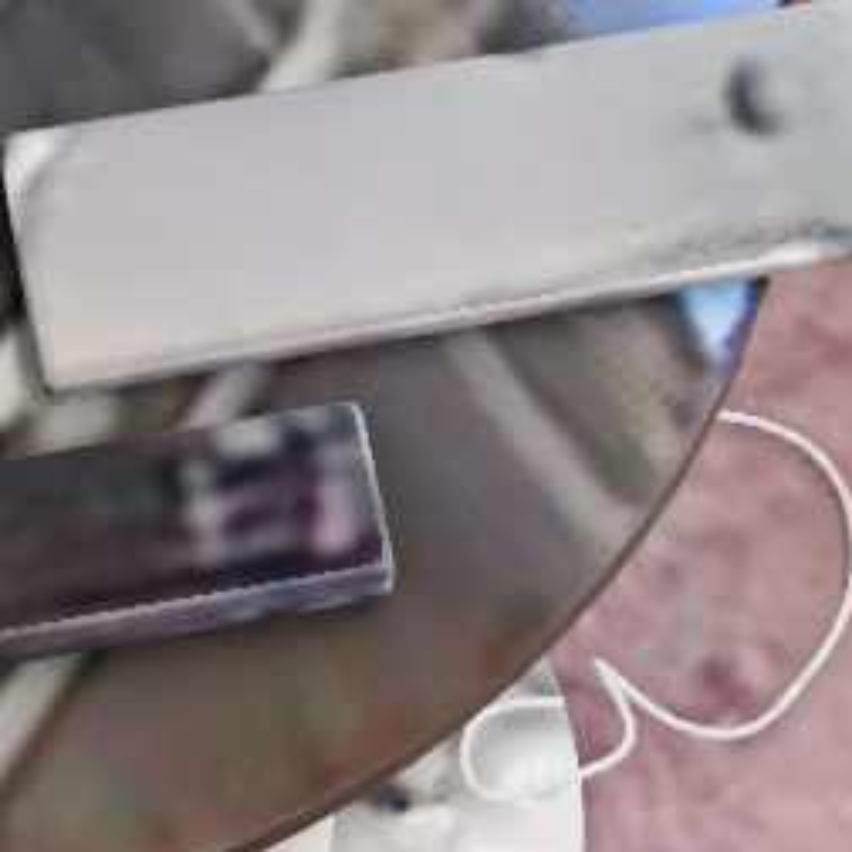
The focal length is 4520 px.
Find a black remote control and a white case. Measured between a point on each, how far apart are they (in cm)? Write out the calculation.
Black remote control: pixel (153, 535), depth ≈ 108.7 cm
White case: pixel (282, 228), depth ≈ 113.7 cm
Gap in the image plane ≈ 8.2 cm
Depth gap = 113.7 - 108.7 = 5.0 cm
Straight-line distance = √(gap in the image plane² + depth gap²) = √(8.2² + 5.0²) = 9.6 cm
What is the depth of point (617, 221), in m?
1.139
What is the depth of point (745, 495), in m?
1.692
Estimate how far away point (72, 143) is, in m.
1.147
